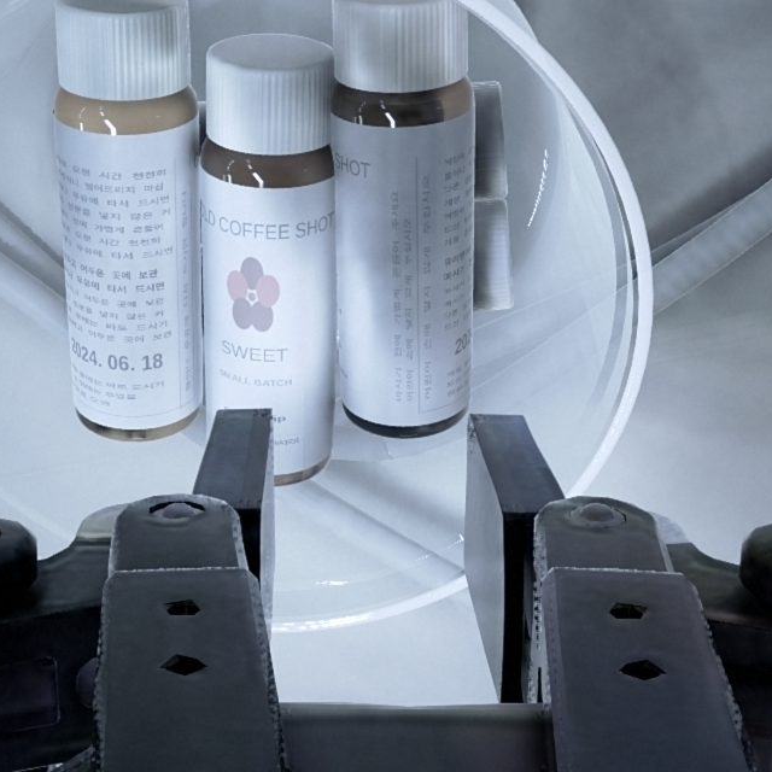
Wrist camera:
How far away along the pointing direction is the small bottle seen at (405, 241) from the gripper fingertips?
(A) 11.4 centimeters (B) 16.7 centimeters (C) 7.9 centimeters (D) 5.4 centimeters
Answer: D
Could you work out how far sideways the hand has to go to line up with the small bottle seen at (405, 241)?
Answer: 0.8 centimeters to the right
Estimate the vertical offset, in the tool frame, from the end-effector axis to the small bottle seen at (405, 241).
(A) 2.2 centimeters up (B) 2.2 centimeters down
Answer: A
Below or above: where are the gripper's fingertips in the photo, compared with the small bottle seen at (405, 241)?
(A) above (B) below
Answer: B
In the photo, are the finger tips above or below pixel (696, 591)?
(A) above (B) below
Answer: A
